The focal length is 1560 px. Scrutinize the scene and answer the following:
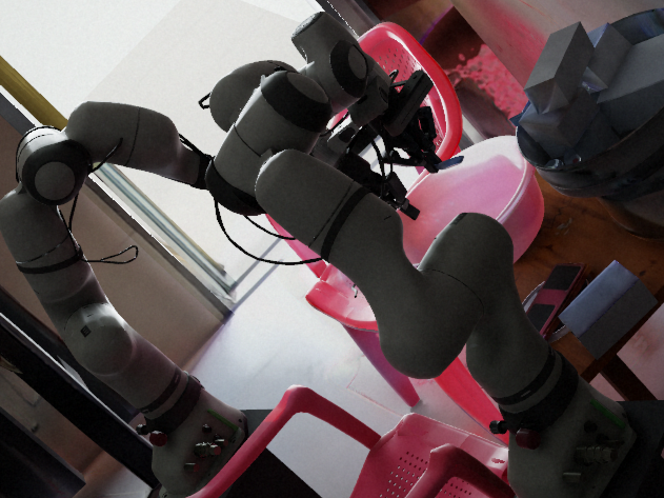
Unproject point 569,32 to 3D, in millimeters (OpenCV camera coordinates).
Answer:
(387, -353, 2530)

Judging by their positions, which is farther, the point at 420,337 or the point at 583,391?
the point at 583,391

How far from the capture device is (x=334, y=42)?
2.528 meters

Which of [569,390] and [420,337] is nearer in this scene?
[420,337]

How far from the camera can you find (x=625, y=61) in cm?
256.0

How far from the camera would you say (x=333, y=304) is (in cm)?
335.9

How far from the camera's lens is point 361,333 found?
11.525 ft

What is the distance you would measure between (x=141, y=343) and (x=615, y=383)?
0.866 meters

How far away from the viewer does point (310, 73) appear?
2.499m

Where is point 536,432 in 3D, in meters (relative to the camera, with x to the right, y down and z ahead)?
(0.280, 0.252, 2.137)

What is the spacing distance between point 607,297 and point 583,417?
0.280m

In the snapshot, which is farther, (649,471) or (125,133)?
(125,133)

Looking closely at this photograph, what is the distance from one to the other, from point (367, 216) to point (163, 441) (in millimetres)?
979

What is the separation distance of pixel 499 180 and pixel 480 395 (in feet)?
1.737

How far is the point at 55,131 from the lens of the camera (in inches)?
108.26

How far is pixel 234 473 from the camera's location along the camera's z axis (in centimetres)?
275.6

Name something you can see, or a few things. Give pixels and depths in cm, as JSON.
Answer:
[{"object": "long grey carton", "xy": [571, 45], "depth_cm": 250.8}, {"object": "box", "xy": [594, 311], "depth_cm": 238.3}]

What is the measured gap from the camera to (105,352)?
107.57 inches
